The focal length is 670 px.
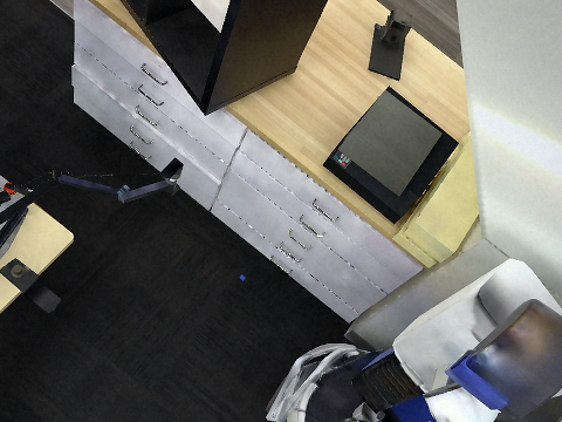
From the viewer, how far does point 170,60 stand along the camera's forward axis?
2258mm

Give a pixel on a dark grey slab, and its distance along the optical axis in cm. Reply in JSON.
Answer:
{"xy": [389, 127], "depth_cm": 222.9}

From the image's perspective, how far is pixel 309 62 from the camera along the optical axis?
8.115ft

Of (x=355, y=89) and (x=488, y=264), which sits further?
(x=355, y=89)

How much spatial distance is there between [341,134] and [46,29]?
167.4 cm

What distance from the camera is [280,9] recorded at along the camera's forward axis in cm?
192.6

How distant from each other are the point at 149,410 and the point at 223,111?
1.20 meters

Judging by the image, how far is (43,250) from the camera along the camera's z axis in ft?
6.78

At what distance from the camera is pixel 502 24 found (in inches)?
57.71

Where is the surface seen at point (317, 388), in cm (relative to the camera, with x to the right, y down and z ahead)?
(13.7, 65.7, 249.6)

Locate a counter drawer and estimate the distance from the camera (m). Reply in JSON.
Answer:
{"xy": [396, 254], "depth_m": 2.313}

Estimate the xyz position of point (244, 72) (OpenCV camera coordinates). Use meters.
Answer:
(-0.117, -0.440, 2.143)

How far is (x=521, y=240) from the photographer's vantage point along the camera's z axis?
6.246ft

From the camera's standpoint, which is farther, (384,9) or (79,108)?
(79,108)

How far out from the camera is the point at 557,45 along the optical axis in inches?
55.99

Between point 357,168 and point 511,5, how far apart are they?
2.844ft

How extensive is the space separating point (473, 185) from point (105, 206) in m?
1.56

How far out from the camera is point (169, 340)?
2.77 meters

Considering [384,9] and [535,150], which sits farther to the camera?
[384,9]
